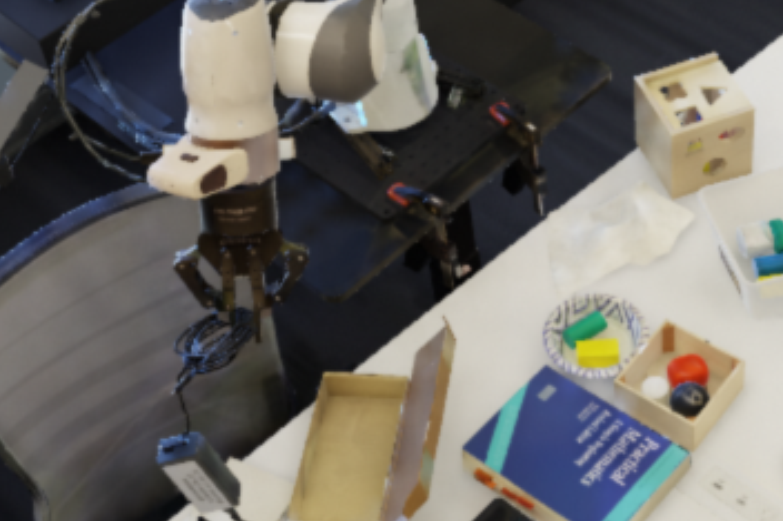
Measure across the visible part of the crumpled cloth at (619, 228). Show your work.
True span ~ 21.6 cm
Opposite edges: (549, 258), (679, 204)
Span in pixels = sqrt((679 - 549)**2 + (258 - 204)**2) = 141 px
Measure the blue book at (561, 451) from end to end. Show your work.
True span ~ 25.0 cm
Opposite edges: (499, 409), (651, 512)
Span in pixels = sqrt((651 - 499)**2 + (512 - 409)**2) = 184 px
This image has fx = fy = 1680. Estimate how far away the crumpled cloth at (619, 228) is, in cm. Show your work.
Depth = focal length * true span / span in pixels = 1680 * 21.6 / 141 = 257.4 cm
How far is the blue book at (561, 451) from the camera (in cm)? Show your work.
Depth = focal length * true span / span in pixels = 1680 * 25.0 / 184 = 228.3 cm
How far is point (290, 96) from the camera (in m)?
1.671
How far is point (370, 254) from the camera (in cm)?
239.3
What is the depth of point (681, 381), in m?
2.319
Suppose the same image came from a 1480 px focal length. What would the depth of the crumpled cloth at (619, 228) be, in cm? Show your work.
Depth = focal length * true span / span in pixels = 1480 * 21.6 / 141 = 226.7 cm
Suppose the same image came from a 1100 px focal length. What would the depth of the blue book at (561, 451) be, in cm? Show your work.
Depth = focal length * true span / span in pixels = 1100 * 25.0 / 184 = 149.5 cm
